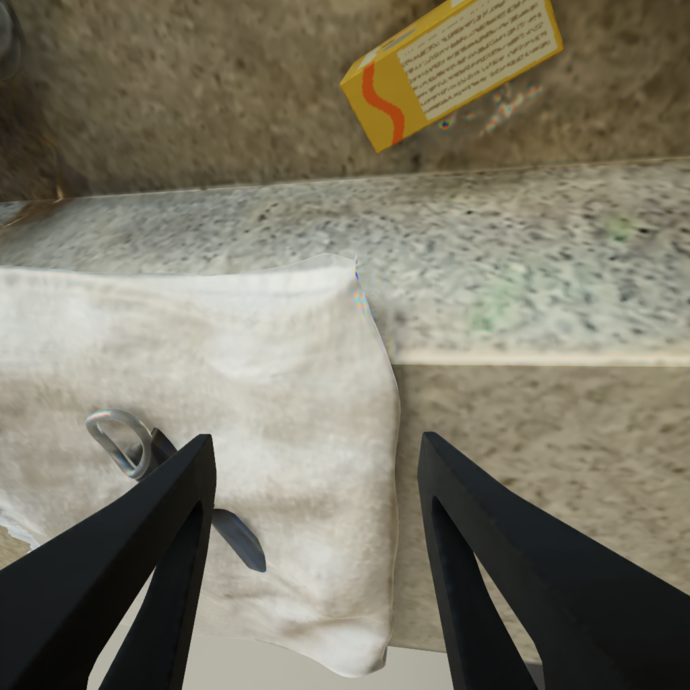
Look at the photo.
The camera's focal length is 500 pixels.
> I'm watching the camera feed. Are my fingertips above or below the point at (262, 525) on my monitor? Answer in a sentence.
The fingertips appear above the point at (262, 525) in the camera image.
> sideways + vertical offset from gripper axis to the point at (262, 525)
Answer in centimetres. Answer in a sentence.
The in-plane displacement from the gripper axis to the point at (262, 525) amounts to 2.6 centimetres to the left and 8.9 centimetres down.
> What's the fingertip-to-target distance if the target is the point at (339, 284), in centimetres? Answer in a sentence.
I'd put it at 5.0 centimetres.
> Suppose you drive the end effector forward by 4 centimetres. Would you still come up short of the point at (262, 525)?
yes
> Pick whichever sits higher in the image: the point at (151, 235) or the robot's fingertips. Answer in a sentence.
In the image, the point at (151, 235) appears higher than the robot's fingertips.
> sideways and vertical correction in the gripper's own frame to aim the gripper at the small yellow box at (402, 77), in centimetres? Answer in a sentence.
The sideways and vertical offset from the gripper's axis to the small yellow box at (402, 77) is 3.5 centimetres to the right and 7.6 centimetres up.
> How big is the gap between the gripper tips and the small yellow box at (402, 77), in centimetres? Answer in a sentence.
Distance is 15.2 centimetres.
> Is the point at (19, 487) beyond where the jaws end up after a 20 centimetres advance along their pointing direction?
no
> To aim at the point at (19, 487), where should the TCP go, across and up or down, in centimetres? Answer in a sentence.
Correction is 13.0 centimetres to the left and 7.8 centimetres down.
